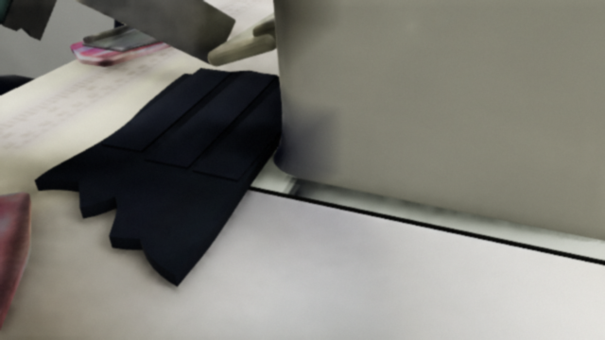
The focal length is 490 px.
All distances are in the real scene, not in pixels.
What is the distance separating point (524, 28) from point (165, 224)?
11.0 cm

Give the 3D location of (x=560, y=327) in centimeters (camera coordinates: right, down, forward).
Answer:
(6.3, 3.9, 12.0)

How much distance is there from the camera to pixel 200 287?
0.425ft

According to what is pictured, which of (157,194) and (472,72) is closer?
(472,72)

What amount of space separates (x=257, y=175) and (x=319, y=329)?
6.9cm

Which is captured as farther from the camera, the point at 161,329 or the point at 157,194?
the point at 157,194

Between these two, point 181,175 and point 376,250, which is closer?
point 376,250

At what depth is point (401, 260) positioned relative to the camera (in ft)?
0.456

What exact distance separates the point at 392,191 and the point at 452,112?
0.111 feet

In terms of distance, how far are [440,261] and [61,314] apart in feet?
0.333

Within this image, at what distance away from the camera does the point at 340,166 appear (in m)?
0.161

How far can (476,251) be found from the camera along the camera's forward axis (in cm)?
14.2

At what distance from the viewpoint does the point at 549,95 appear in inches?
5.04

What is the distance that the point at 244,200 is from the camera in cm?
16.2

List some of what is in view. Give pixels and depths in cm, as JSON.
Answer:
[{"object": "dark fabric strip", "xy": [175, 151], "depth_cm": 17.3}, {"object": "sewing machine lever", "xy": [250, 47], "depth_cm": 15.1}]

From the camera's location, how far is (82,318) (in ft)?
0.396

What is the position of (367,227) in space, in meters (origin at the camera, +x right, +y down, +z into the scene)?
(0.020, 0.018, 0.151)

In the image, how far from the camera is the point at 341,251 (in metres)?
0.142
